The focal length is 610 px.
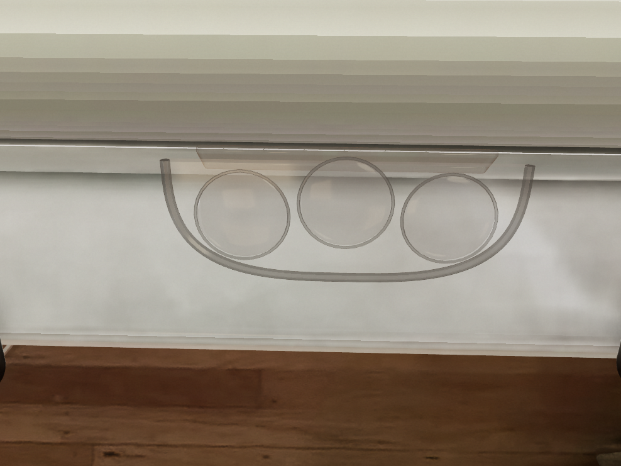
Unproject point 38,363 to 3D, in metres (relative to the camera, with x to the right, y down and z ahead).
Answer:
(-0.389, 0.186, 0.876)

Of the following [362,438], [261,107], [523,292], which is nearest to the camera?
[261,107]

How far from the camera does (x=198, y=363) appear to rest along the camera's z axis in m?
0.88

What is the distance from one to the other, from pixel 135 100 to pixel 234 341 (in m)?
0.05

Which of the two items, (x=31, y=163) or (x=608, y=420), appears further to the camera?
(x=608, y=420)

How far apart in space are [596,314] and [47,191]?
105mm

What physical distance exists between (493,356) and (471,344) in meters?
0.81

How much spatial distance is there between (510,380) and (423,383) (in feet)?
0.40

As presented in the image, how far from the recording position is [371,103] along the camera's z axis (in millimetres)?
80

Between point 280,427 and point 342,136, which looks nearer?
point 342,136

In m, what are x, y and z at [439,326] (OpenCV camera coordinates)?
(0.023, 0.017, 0.112)

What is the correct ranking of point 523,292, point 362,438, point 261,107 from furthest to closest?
point 362,438 → point 523,292 → point 261,107

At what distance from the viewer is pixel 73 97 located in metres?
0.08

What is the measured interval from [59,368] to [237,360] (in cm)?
25.5

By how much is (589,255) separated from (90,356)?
2.839ft

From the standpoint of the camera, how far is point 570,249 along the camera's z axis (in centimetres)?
11.4

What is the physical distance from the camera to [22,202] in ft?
0.38

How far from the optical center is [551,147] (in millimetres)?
90

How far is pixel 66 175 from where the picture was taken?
11.7cm

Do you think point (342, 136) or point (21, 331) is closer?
point (342, 136)

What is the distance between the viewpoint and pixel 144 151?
9.3 centimetres

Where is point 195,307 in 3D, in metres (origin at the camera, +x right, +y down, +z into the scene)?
(-0.021, 0.014, 0.113)

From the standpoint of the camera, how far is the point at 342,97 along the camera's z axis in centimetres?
7.7
